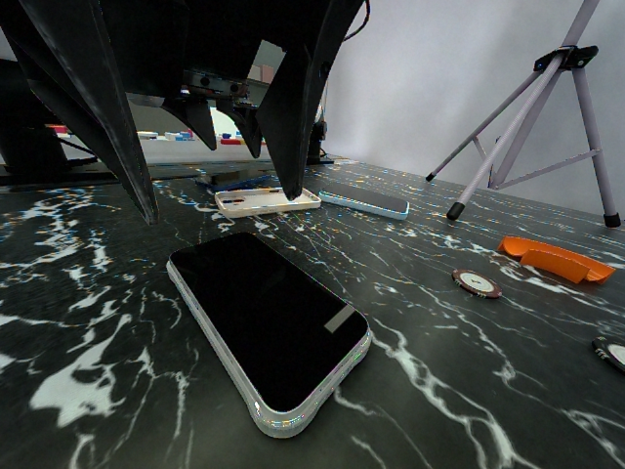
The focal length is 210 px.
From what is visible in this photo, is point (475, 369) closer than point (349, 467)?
No

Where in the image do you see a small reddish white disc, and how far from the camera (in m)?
(476, 282), 0.196 m

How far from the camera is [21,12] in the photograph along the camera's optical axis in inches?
2.91

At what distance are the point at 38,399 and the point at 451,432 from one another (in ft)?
0.604

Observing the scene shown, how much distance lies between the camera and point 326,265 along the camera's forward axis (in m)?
0.203

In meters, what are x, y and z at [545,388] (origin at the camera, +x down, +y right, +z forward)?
(0.087, 0.132, 0.119)

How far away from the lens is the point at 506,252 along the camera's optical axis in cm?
26.8

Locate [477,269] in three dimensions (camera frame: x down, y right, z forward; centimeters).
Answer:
(3.7, 17.6, 22.5)

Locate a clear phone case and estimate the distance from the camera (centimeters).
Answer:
(276,432), 8.4 centimeters

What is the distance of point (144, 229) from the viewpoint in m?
0.226

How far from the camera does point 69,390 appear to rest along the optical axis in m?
0.096

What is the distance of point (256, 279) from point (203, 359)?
0.052 metres

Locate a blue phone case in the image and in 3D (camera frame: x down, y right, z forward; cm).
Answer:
(395, 214), at (-3.1, 12.9, 32.5)

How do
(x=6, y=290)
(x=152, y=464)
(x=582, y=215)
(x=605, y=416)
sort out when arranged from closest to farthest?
(x=152, y=464), (x=605, y=416), (x=6, y=290), (x=582, y=215)

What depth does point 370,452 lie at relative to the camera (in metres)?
0.088

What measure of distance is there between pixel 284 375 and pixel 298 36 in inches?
6.94

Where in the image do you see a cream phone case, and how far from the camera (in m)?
(263, 197), 0.341 m

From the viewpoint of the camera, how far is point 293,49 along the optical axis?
4.87 inches

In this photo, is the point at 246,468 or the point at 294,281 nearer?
the point at 246,468

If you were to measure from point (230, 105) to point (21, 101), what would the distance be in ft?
0.906

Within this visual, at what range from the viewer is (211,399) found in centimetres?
9.8
